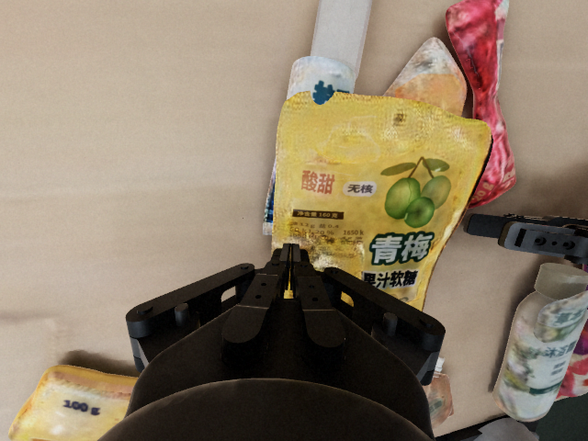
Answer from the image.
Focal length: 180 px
* **depth at point (x=302, y=173) (centimetres):** 14
* **camera depth of the shower gel bottle at (x=519, y=390) (centimetres):** 25
* **point (x=254, y=25) camera range (centimetres):** 13
* **nearest to cam (point (x=530, y=89)|point (x=503, y=326)):** point (x=530, y=89)
